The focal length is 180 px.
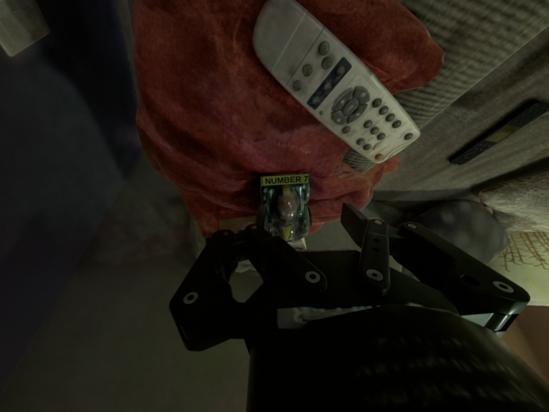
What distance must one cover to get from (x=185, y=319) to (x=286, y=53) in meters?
0.156

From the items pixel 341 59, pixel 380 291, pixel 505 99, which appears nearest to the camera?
pixel 380 291

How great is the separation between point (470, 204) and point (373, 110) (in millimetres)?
968

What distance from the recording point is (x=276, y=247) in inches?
3.68

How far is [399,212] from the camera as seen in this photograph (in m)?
0.853

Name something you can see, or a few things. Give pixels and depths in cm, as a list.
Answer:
- long black remote control (486,141): 49.2 cm
- light grey remote control (328,92): 13.6 cm

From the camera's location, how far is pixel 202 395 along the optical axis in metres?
0.709

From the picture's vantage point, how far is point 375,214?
770 millimetres

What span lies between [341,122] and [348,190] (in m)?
0.099

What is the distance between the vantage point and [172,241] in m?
0.895

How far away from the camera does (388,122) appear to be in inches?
6.10

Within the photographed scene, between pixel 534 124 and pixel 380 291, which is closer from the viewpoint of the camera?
pixel 380 291

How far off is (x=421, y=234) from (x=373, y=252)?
4.5 cm

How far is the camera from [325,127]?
0.174 meters

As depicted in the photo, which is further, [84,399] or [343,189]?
[84,399]

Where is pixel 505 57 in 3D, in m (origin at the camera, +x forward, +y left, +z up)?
(0.141, -0.179, 0.116)

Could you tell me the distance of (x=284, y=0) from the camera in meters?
0.102

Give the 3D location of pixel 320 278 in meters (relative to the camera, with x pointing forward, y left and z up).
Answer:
(0.074, -0.019, -0.030)
